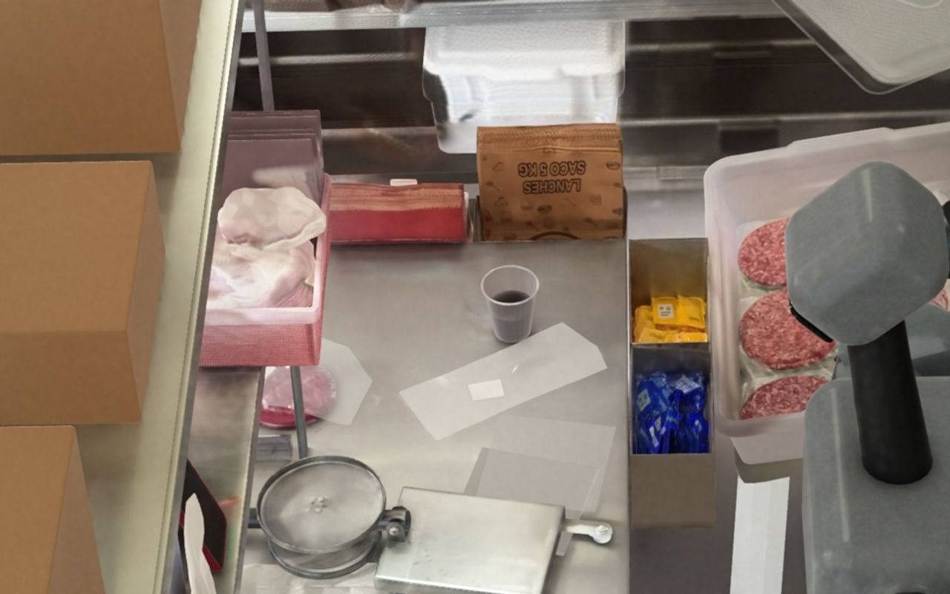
**Question:** Find the distance between the translucent grey sheet at pixel (511, 460) and the camera. A rough figure will do. Spell it out.
**Answer:** Four hundred sixteen centimetres.

**Question:** From this vantage point, how far off is the translucent plastic wrapper? A rough figure will do. Spell it out.
**Answer:** Four hundred twenty-seven centimetres.

**Question:** What distance is there between the translucent grey sheet at pixel (511, 460) and the translucent plastic wrapper at pixel (502, 379)? A rough figure will do. Spell it out.
**Answer:** Fifteen centimetres.

**Question:** How long is it, the translucent plastic wrapper? A rough figure will do. Spell it out.
**Answer:** Twenty-five centimetres.

**Question:** What's the distance to the pink plastic basket at pixel (284, 350) from the camera position? A rough figure will do. Spell it out.
**Answer:** Three hundred sixty-eight centimetres.

